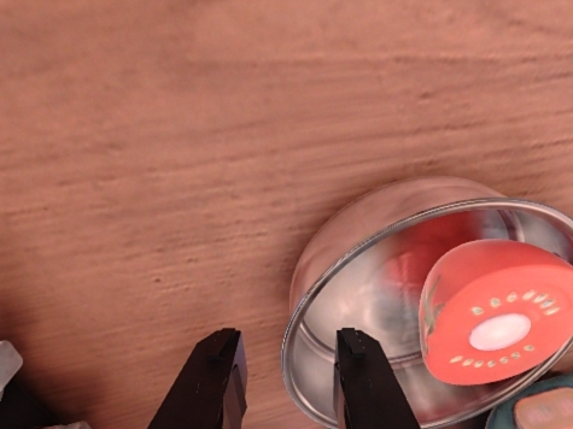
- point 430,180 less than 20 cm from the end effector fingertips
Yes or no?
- yes
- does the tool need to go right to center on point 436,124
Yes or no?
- yes
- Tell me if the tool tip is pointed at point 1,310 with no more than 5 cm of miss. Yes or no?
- no
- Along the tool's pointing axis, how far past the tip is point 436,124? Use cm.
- Around 3.4 cm forward.
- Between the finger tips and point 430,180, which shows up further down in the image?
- The finger tips are further down in the image.
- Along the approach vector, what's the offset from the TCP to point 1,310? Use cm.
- 1.3 cm or so.
